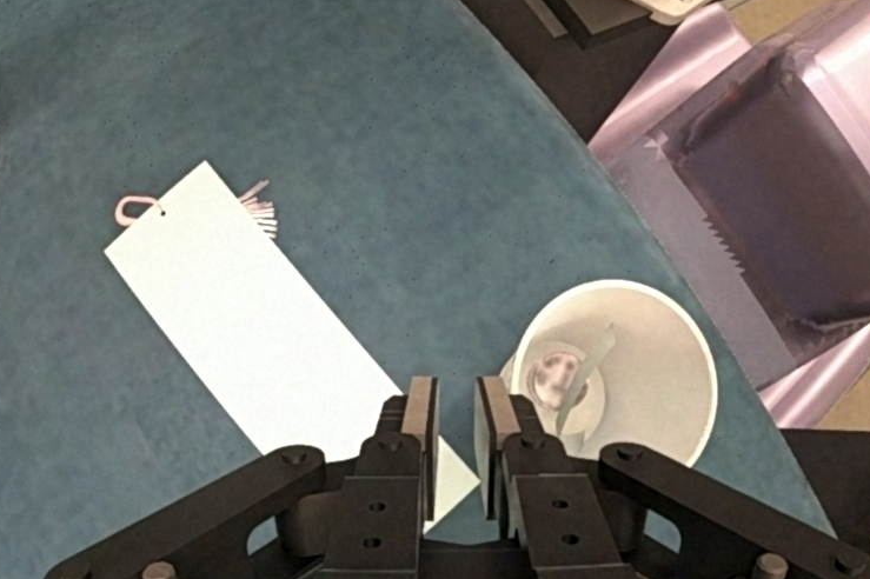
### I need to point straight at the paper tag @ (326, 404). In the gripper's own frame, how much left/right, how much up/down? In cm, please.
Shift 5.8 cm left and 4.3 cm down.

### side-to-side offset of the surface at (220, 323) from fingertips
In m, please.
Around 0.110 m left.

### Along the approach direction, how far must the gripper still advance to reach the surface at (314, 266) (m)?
0.138 m or so.

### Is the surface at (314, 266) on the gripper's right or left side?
My answer: left.

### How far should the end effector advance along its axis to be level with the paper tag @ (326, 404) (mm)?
Estimated 112 mm.

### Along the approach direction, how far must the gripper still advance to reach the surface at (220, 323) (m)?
It's 0.122 m.

